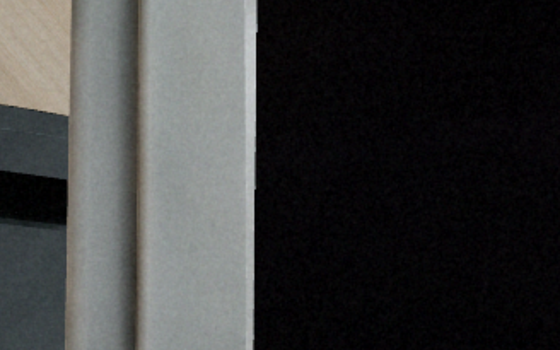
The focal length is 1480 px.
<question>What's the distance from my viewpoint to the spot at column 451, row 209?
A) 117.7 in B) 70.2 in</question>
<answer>B)</answer>
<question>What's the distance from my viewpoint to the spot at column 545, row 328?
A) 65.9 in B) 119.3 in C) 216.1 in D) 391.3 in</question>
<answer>A)</answer>
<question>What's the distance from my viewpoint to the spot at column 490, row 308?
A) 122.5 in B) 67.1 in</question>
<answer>B)</answer>
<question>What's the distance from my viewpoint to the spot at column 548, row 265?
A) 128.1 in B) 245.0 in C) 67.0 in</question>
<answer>C)</answer>
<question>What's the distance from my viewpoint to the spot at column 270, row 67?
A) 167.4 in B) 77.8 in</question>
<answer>B)</answer>
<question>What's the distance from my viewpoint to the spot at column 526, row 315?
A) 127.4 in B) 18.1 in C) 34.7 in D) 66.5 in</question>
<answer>D)</answer>
